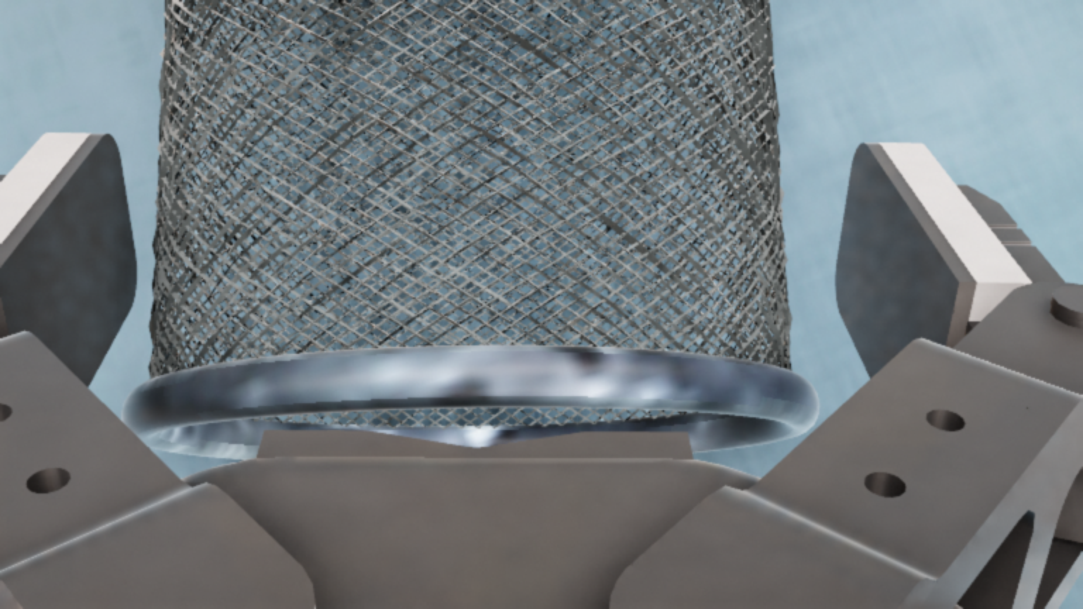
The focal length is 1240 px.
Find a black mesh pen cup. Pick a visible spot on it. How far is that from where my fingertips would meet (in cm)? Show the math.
Where the fingertips would meet: at (489, 193), depth ≈ 15.2 cm
Black mesh pen cup: at (724, 396), depth ≈ 12.2 cm
Ahead = object depth - fingertip depth = 12.2 - 15.2 = -3.0 cm
Right of the fingertips ≈ 2.4 cm
Down from the fingertips ≈ 2.3 cm
Distance = sqrt(ahead^2 + right^2 + down^2) = sqrt((-3.0)^2 + 2.4^2 + 2.3^2) = 4.5 cm
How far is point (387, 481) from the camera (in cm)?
8.4
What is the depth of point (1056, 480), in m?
0.086
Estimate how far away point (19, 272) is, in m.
0.113
